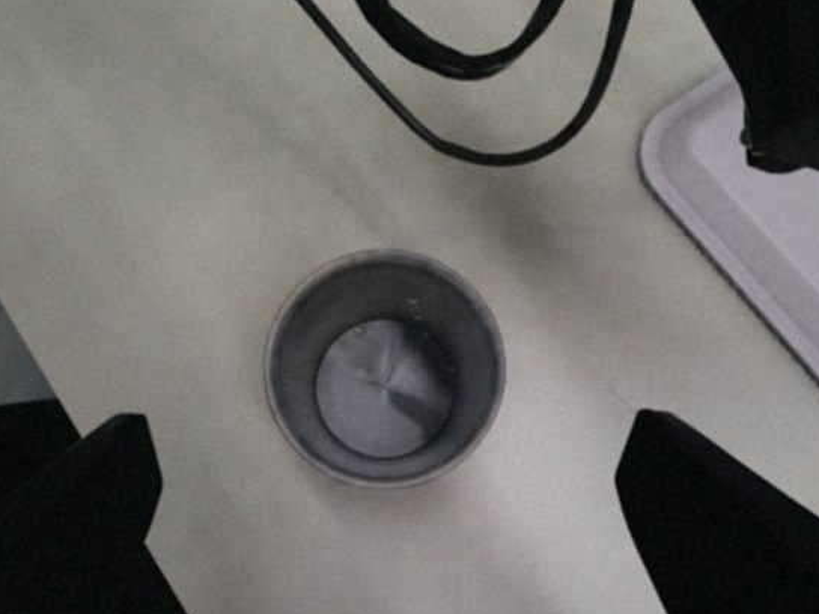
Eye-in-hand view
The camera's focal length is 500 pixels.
Prompt: The metal cup at <356, 389>: how wide in millimeters? Leave out the unit.
Response: 69

Prompt: How much distance separates the camera from the metal cup at <356, 389> in millimeters? Leave out the unit.
Response: 215

